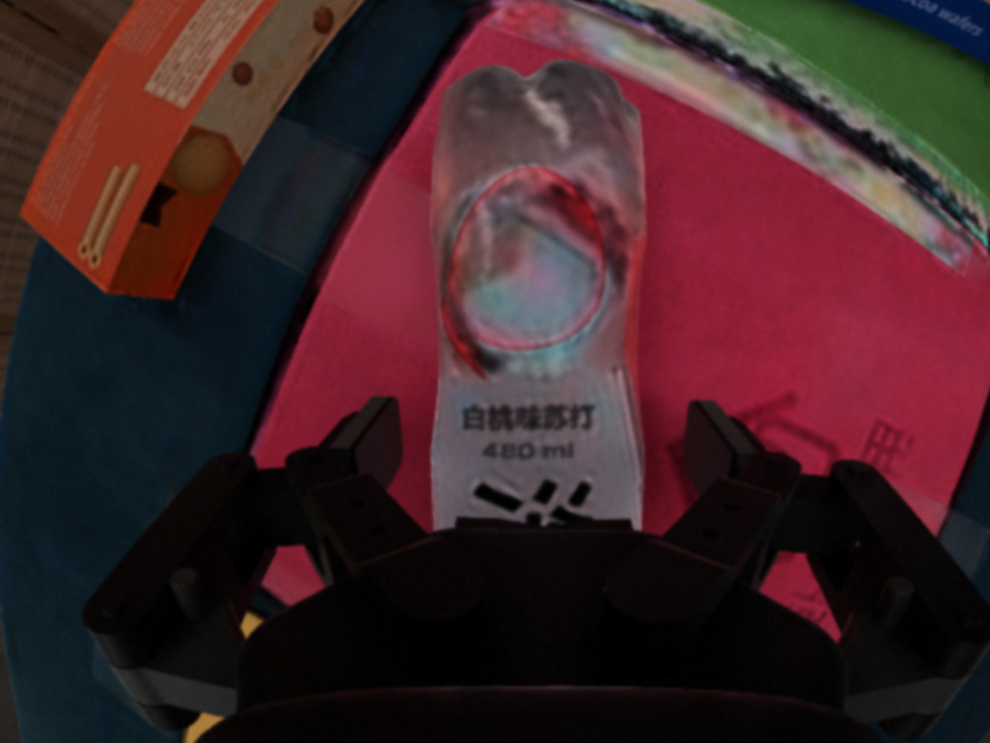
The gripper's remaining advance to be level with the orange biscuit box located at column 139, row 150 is 0.4 inches.
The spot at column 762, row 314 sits 3.7 inches from the gripper's fingertips.
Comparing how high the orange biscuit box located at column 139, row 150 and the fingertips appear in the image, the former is higher.
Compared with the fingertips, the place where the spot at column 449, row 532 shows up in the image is lower.
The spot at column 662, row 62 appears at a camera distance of 7.0 inches.
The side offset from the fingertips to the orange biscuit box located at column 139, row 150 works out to 5.9 inches left.
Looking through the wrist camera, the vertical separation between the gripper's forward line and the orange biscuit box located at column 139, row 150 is 3.8 inches up.
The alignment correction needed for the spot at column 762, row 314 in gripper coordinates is 3.3 inches right and 1.1 inches up.
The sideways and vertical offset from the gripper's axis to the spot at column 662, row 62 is 1.9 inches right and 4.9 inches up.
